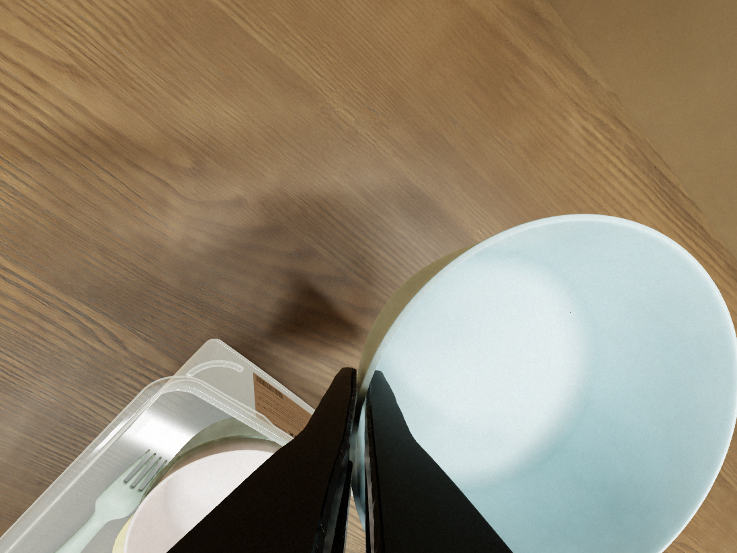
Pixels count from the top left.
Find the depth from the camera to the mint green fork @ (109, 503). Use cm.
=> 21 centimeters
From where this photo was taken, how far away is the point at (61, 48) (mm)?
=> 190 millimeters
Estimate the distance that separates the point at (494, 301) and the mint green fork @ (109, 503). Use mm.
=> 284 millimeters
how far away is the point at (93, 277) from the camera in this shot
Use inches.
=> 8 inches
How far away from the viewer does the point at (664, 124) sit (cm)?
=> 30 centimeters
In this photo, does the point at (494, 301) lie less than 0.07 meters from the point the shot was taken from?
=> no
